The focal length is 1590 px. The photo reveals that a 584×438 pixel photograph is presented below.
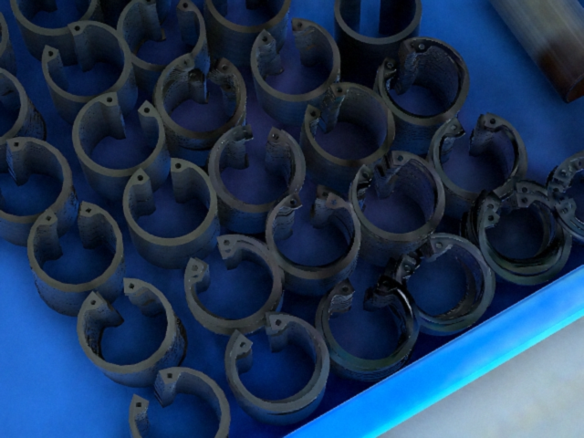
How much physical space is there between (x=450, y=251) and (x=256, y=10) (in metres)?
0.148

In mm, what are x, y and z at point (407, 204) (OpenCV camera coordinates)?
(46, -6, 633)

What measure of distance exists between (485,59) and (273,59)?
0.091 metres

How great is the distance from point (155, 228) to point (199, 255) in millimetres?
27

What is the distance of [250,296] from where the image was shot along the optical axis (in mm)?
615

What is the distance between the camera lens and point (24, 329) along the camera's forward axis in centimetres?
60.9

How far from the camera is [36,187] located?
0.639 meters

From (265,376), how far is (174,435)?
41 millimetres

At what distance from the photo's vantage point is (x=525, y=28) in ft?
2.141

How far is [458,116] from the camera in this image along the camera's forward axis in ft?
2.141

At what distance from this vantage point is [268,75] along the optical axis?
2.174 ft

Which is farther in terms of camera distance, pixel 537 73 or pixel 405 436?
pixel 537 73

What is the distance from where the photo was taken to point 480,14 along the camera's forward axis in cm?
67.7

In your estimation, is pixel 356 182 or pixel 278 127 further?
pixel 278 127

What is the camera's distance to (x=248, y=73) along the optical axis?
66.4 centimetres

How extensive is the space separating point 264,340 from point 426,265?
71 mm

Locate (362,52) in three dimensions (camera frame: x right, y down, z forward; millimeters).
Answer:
(28, -66, 635)

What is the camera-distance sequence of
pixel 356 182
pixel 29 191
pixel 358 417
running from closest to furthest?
1. pixel 358 417
2. pixel 356 182
3. pixel 29 191

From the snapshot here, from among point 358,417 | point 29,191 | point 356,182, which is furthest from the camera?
point 29,191

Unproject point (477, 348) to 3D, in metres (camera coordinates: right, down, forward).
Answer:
(0.066, 0.046, 0.570)

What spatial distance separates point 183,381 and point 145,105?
0.366ft

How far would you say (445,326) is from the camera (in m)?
0.575
